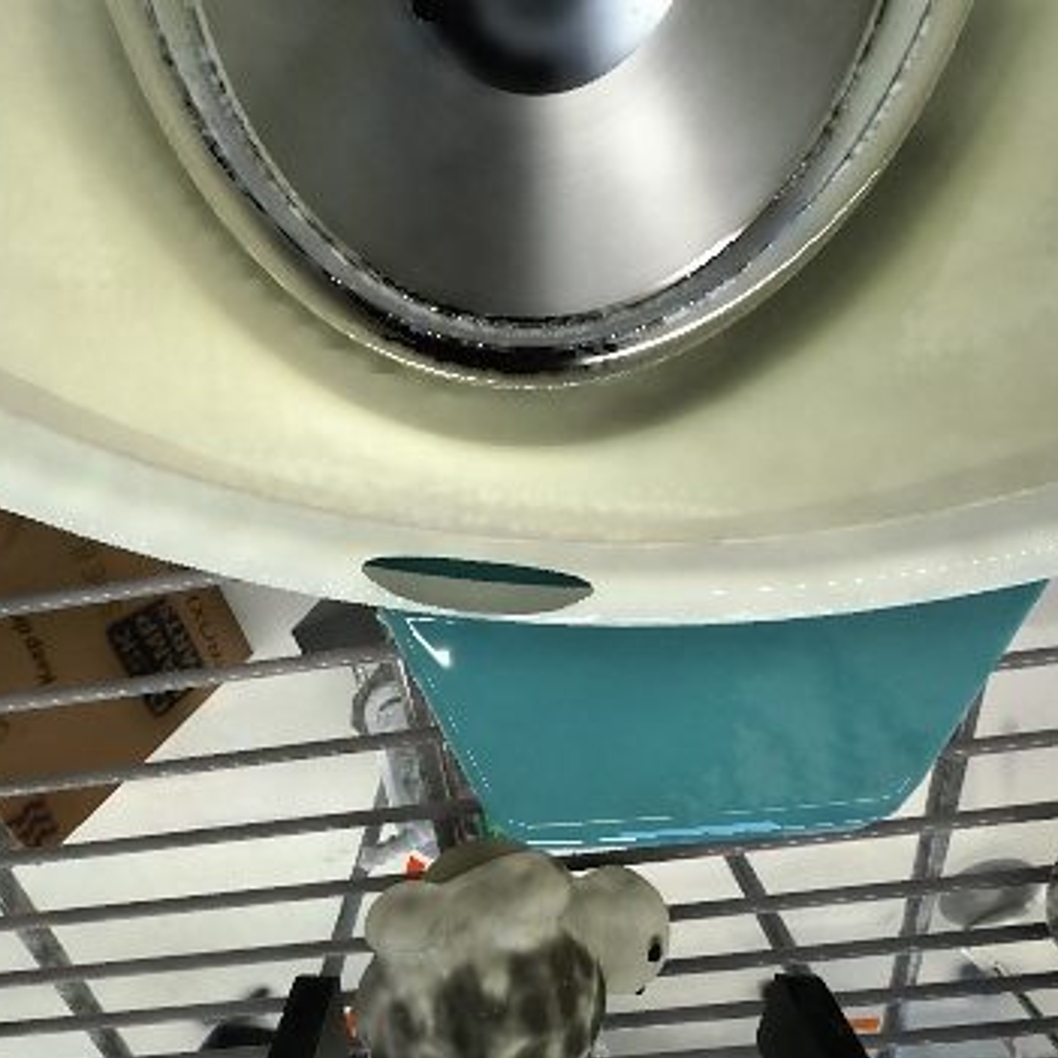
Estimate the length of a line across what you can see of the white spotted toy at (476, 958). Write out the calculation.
Real size ~ 4.5 cm
Edges: (389, 889), (593, 1051)
Apparent size = sqrt((593 - 389)**2 + (1051 - 889)**2) = 260 px
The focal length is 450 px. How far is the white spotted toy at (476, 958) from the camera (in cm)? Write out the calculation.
Depth = focal length * real size / apparent size = 450 * 4.5 / 260 = 7.8 cm
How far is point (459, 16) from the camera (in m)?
0.051
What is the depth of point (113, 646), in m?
0.627
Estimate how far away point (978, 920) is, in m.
1.117
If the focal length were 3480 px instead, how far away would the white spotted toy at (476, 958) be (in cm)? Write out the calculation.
Depth = focal length * real size / apparent size = 3480 * 4.5 / 260 = 60.2 cm
